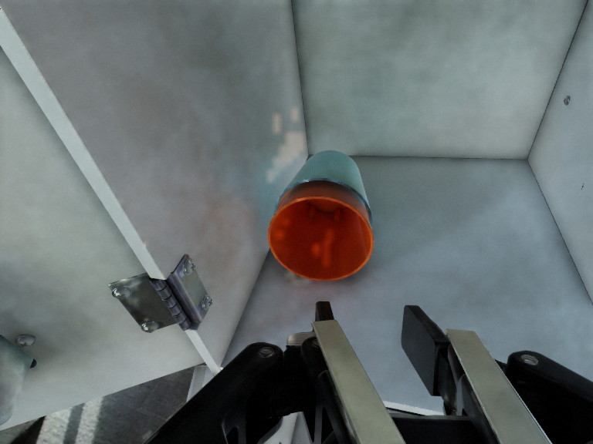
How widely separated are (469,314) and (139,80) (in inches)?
9.42

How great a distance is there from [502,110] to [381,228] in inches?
6.75

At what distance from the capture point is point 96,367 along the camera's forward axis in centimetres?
20.3

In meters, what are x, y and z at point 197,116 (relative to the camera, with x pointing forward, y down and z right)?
(0.177, -0.056, -0.052)

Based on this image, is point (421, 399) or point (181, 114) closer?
point (181, 114)

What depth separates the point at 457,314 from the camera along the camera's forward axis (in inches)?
9.14

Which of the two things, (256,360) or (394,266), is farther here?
(394,266)

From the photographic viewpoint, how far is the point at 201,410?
85 mm

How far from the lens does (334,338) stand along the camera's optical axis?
106mm

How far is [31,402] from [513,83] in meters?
0.45

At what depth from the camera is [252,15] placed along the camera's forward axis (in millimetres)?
232

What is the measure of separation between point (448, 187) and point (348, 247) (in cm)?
13.5

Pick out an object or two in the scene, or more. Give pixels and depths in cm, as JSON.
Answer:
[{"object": "light blue cup", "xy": [345, 170], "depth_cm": 26.6}]

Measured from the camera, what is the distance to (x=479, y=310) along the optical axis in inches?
9.16

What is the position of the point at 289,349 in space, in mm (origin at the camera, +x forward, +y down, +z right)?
(124, 47, -3)

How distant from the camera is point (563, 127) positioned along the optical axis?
28.4 centimetres

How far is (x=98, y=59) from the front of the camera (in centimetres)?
11.7
